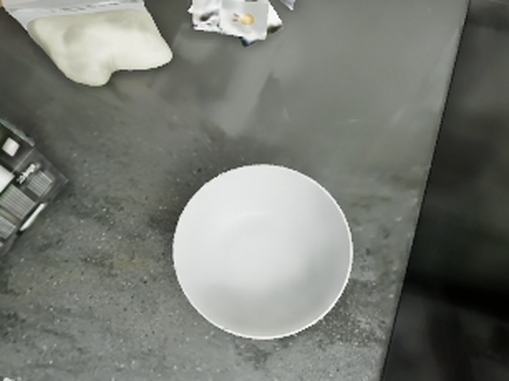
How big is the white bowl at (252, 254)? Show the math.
True size ≈ 17.3 cm
Edge pixels: (182, 211), (342, 291)
Apparent size = √((342 − 182)² + (291 − 211)²) = 179 px
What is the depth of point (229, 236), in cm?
50.3
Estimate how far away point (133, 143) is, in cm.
53.8
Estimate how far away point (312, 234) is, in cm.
49.0
